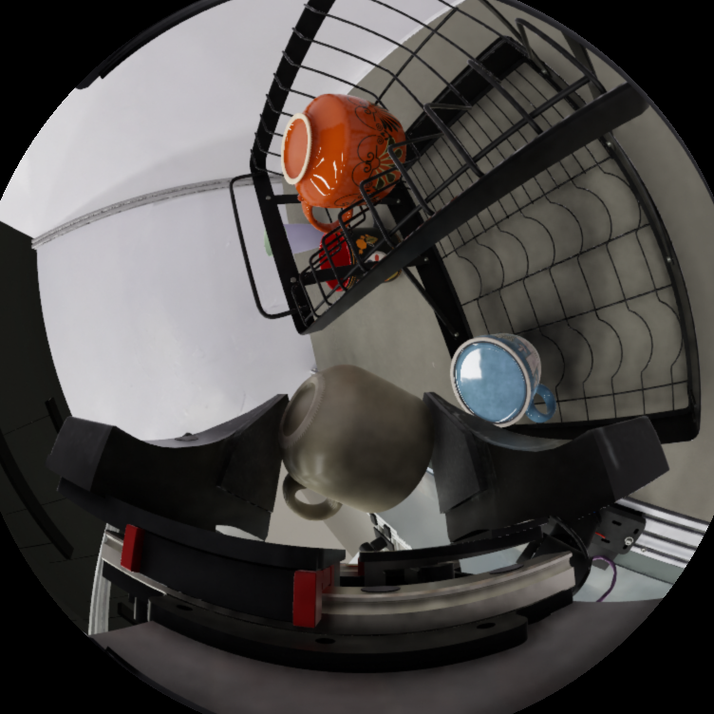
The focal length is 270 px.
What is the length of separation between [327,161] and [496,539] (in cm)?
18.3

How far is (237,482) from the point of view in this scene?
0.08 meters

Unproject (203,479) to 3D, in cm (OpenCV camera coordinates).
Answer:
(-4.3, 3.4, 6.1)

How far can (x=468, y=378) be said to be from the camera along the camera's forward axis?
26.0 cm

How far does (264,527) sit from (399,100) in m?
0.55

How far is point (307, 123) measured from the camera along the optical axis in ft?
0.35

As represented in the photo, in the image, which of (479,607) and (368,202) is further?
(368,202)

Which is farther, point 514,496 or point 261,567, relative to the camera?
point 514,496

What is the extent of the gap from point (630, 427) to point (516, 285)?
0.31 m

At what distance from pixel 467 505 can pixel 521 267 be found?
0.959 feet

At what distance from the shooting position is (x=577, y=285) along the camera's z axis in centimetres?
21.5

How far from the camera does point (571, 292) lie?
224mm

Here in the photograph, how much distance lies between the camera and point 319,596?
0.078 ft

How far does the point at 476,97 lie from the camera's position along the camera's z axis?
187mm

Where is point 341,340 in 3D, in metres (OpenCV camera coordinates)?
(-0.042, -0.045, 0.719)

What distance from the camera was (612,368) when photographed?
19.9 centimetres

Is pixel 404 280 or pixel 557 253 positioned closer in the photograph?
pixel 557 253
